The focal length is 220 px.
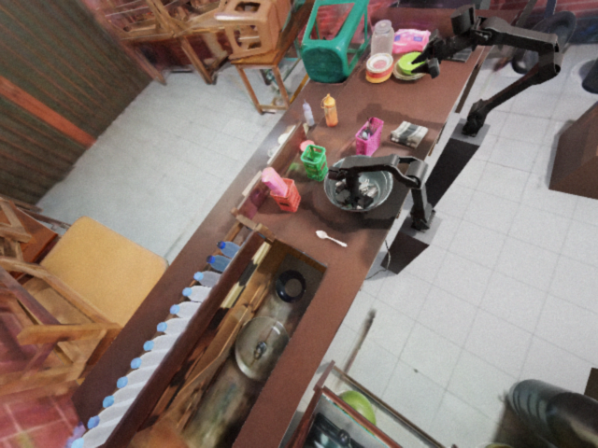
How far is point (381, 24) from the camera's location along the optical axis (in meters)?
1.279

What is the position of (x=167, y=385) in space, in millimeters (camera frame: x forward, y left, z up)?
(984, 584, -717)

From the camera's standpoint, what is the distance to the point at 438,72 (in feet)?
2.832

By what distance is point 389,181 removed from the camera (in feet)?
3.320

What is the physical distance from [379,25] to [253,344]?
2005 millimetres

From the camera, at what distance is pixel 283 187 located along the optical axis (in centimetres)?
106.1

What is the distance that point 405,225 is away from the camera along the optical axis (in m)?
1.026

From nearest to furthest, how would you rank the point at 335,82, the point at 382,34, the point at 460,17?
the point at 460,17 → the point at 382,34 → the point at 335,82

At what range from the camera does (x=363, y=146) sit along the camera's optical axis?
1.093 m

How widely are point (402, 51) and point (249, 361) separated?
2134 mm

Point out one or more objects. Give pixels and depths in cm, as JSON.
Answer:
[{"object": "green plastic stool", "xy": [331, 68], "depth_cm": 144.7}]

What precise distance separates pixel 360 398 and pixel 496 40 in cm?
183.8

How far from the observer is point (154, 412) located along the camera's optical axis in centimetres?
98.0

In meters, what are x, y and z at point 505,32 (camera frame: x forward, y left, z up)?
(0.742, -0.690, 0.643)

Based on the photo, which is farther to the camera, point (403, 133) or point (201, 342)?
point (403, 133)

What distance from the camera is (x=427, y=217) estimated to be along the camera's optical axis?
891 mm

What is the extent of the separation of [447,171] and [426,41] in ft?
2.654
